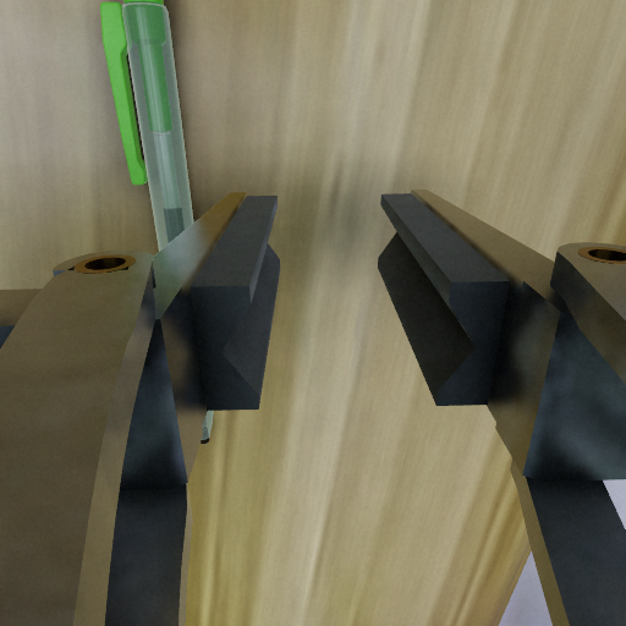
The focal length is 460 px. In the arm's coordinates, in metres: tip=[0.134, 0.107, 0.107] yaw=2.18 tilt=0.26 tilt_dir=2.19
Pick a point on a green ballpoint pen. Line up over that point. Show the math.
Green ballpoint pen: pixel (149, 76)
Going straight down, the gripper lands at: (297, 207)
Gap right in the picture ≈ -0.039 m
Gap up in the picture ≈ 0.035 m
Picture right, in the arm's axes = (cos(yaw), sin(yaw)) = (cos(2.18), sin(2.18)) = (-0.572, 0.820)
Picture up, in the arm's axes = (-sin(yaw), cos(yaw)) = (-0.820, -0.572)
Move = gap right × picture right + gap up × picture up = -0.039 × (-0.572, 0.820) + 0.035 × (-0.820, -0.572) = (-0.006, -0.052) m
Target = tip + move = (0.134, 0.107) + (-0.006, -0.052) = (0.128, 0.055) m
Distance to move = √((-0.006)² + (-0.052)²) = 0.052 m
Already lined up (within 0.02 m)? 0.052 ≥ 0.02, so no
